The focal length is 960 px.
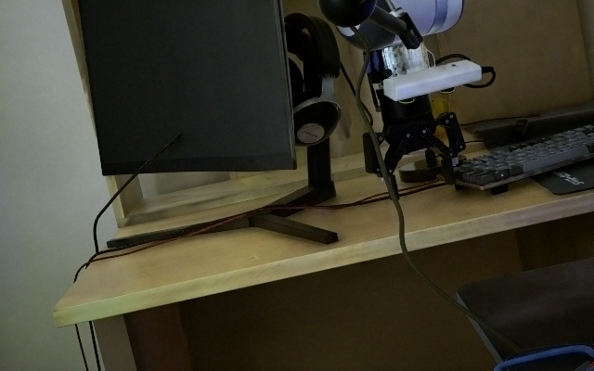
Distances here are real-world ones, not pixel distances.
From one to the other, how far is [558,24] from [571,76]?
0.114 meters

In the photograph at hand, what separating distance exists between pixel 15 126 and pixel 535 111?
3.694 ft

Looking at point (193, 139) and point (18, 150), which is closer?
point (193, 139)

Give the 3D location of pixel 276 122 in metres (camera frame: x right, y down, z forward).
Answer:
(-0.026, -0.079, 1.212)

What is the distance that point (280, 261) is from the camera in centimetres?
126.5

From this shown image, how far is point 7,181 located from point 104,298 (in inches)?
36.54

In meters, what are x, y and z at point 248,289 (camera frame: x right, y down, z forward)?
(-0.103, 0.220, 2.023)

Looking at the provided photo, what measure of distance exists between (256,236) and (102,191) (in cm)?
74.9

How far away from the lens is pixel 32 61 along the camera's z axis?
2.068 m

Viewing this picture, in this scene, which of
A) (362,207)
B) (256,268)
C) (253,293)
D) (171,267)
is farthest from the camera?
(253,293)

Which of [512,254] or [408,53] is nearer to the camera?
[408,53]

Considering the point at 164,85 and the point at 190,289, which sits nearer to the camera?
the point at 190,289

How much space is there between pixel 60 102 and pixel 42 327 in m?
0.507

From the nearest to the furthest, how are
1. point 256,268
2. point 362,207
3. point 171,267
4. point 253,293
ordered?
point 256,268 < point 171,267 < point 362,207 < point 253,293

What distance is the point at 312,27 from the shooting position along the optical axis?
155.5 centimetres

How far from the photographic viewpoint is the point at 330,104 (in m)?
1.565

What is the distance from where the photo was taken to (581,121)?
5.962ft

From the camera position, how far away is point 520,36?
2041mm

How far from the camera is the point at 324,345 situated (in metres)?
2.045

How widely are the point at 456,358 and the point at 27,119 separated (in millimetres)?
1060

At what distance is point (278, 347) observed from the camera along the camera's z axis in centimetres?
204.3

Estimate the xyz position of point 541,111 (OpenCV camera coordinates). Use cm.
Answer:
(52.5, -15.8, 205.9)

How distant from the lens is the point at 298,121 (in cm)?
156.1
